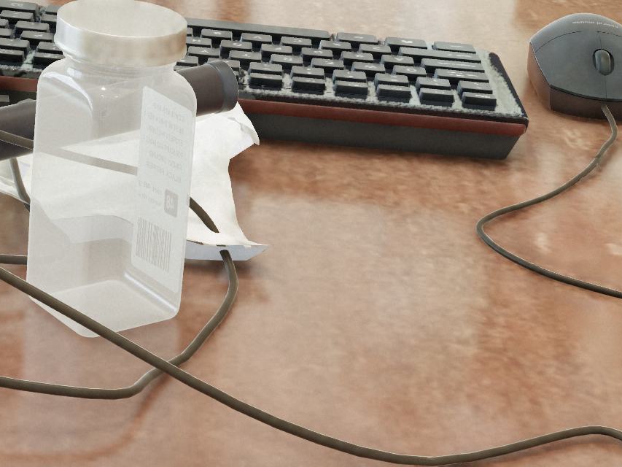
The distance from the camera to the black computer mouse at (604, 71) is 0.974 meters.
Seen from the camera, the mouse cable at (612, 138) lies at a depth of 0.933 meters.
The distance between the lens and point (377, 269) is 0.785 meters.
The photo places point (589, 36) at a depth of 0.994 meters.
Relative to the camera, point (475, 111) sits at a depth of 0.893 meters.
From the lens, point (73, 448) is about 0.636 meters away.
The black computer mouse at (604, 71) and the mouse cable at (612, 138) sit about 0.053 meters from each other.
